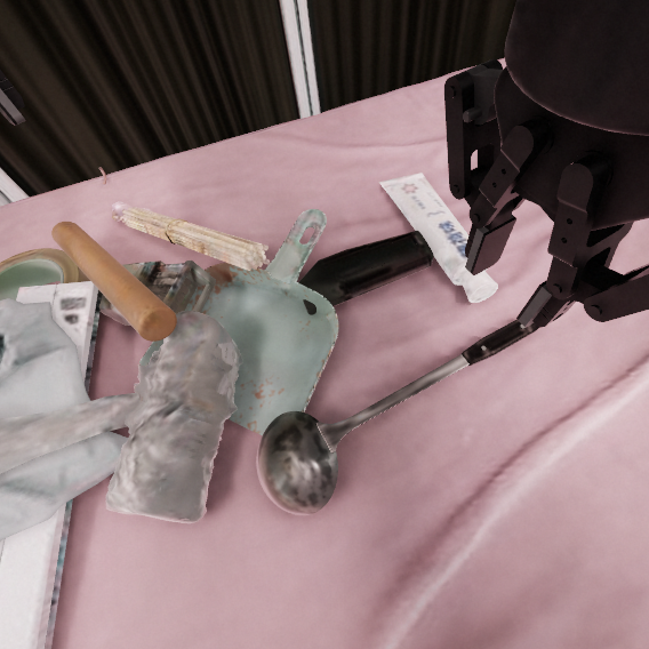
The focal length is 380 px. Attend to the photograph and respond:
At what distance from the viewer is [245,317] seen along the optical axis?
1.184 feet

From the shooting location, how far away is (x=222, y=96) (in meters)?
0.798

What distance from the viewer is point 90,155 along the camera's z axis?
2.279ft

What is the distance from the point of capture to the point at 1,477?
27.2 centimetres

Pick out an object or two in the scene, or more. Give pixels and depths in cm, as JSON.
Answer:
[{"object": "brown wooden rolling pin", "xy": [70, 239], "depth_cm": 36.0}, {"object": "black handled utensil", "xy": [281, 450], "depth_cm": 25.6}, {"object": "white toothpaste tube", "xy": [425, 217], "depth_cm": 37.3}, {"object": "crumpled cloth", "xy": [15, 349], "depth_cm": 30.2}]

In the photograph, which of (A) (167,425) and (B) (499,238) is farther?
(A) (167,425)

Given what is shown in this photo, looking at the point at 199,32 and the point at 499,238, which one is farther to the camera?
the point at 199,32

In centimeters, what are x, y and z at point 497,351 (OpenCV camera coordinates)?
(13.8, 2.1, 30.0)

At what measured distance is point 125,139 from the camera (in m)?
0.718

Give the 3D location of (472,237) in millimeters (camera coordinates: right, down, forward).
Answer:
(86, -51, 215)

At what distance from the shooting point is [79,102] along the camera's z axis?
2.079 feet

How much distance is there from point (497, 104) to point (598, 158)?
0.159ft

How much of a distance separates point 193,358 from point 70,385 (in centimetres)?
10.0

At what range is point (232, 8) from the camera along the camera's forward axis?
0.708 meters

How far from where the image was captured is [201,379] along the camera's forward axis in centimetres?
27.6

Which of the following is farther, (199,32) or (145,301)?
(199,32)

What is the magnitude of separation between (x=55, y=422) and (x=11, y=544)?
7.8 centimetres

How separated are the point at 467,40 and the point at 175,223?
77.6 centimetres
